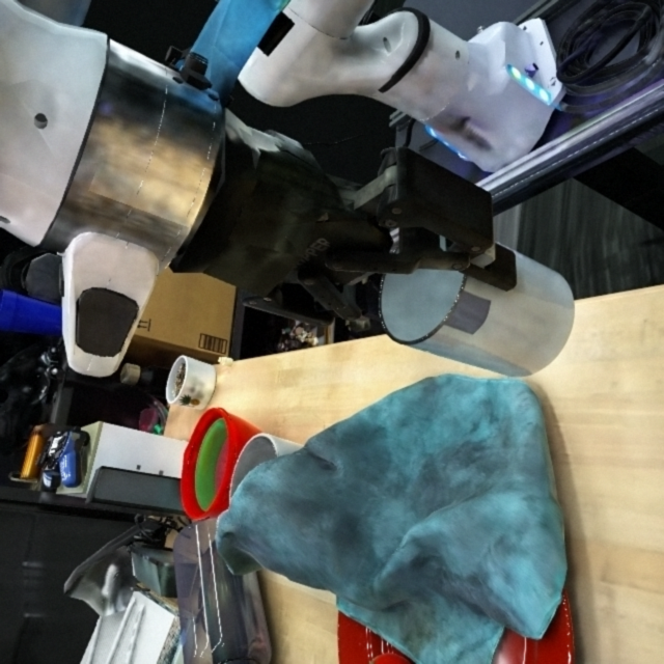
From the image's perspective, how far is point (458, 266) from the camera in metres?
0.316

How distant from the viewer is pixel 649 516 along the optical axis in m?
0.433

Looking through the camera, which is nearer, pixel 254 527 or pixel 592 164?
pixel 254 527

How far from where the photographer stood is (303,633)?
2.319ft

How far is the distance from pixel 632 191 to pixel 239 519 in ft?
2.796

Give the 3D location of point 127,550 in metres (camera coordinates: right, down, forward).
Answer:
(-0.313, 0.333, 1.015)

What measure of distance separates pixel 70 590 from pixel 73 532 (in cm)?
40.1

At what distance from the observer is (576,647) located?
17.73 inches

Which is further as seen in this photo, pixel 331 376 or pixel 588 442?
pixel 331 376

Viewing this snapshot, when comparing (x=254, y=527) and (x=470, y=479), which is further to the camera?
(x=254, y=527)

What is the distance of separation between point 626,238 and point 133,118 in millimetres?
1670

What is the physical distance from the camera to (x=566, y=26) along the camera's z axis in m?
0.915

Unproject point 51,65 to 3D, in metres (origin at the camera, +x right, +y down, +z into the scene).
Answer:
(-0.096, -0.091, 0.227)

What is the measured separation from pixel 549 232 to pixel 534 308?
65.26 inches

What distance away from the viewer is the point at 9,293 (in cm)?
144.4

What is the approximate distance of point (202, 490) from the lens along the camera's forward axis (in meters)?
0.878

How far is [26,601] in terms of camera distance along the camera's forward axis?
131.6 centimetres

